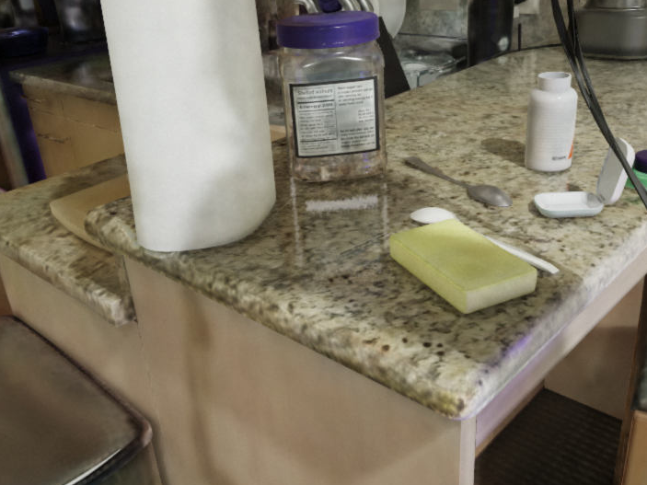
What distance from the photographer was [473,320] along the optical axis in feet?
1.65

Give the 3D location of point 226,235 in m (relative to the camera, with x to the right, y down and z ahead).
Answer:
(-0.093, -0.007, 0.644)

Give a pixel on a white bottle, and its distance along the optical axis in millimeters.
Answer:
[553,136], 734 millimeters

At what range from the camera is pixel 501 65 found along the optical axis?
1.25 metres

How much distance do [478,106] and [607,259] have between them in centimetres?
49.2

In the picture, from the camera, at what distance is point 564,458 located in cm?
166.5

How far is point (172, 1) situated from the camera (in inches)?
22.10

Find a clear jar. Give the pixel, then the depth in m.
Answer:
(339,147), 0.754 m

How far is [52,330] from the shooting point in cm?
105.2

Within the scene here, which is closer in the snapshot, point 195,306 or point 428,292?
point 428,292

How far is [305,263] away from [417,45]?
1.08 m

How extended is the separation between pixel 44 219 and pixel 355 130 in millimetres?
545

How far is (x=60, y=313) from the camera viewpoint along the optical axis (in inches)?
39.24

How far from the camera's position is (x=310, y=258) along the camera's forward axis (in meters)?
0.61

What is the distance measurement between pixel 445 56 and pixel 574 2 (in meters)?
0.30

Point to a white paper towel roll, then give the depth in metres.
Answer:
[176,184], 0.617 metres

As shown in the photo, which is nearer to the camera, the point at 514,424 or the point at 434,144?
the point at 434,144

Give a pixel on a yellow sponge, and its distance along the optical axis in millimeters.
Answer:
(477,275), 519 millimeters

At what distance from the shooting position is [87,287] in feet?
2.68

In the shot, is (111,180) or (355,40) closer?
(355,40)

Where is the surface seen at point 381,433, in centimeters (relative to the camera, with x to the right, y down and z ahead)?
(4.8, 15.8, 55.6)
